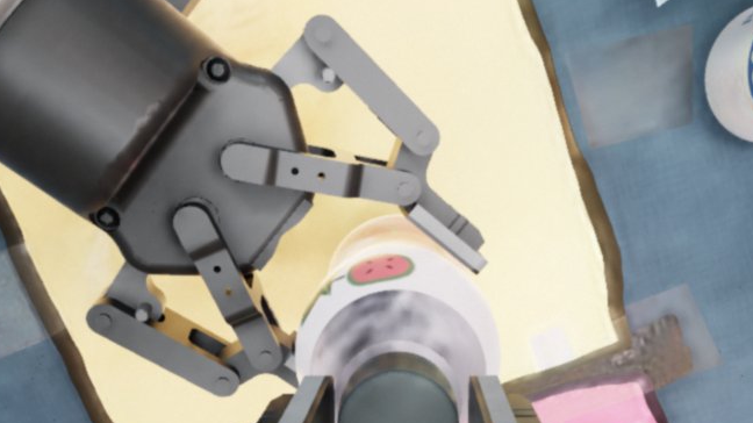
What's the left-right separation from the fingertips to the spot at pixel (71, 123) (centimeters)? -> 9.6 centimetres to the left
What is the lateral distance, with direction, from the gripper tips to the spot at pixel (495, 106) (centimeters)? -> 4.3 centimetres to the right
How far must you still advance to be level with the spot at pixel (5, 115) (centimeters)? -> about 4.7 centimetres
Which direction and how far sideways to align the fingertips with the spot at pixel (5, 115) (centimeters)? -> 11.4 centimetres to the left
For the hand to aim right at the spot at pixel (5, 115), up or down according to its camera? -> up
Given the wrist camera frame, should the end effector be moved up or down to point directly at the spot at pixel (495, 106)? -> up
